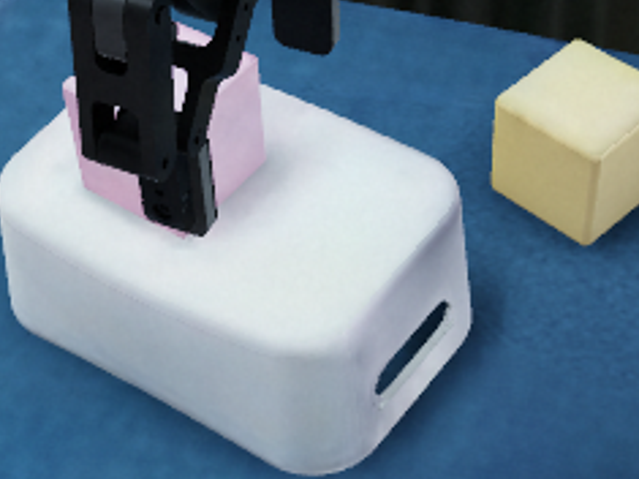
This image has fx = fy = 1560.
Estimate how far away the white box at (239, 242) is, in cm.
82.5
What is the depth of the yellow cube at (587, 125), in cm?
86.0
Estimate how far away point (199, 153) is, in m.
0.455
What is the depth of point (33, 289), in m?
0.841
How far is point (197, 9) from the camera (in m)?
0.439
